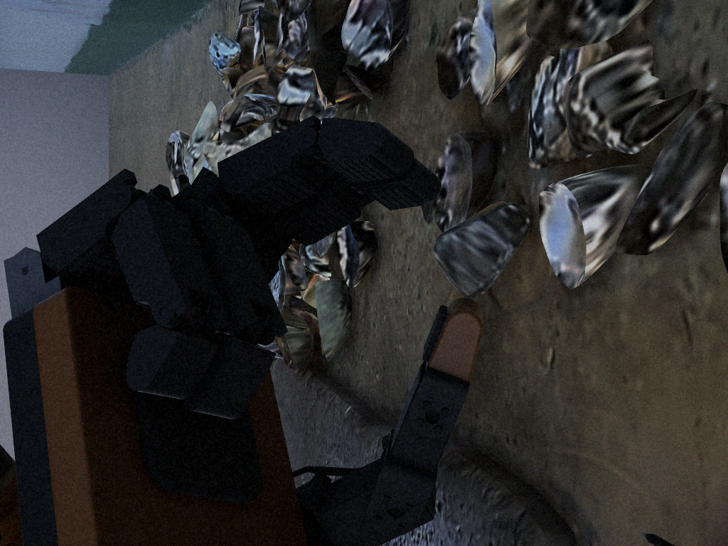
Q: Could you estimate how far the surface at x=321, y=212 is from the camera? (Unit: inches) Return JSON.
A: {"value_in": 17.7}
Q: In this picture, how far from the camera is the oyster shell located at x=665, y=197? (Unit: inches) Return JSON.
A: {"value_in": 13.1}
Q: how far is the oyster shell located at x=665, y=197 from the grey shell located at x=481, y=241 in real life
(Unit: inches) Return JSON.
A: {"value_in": 4.5}
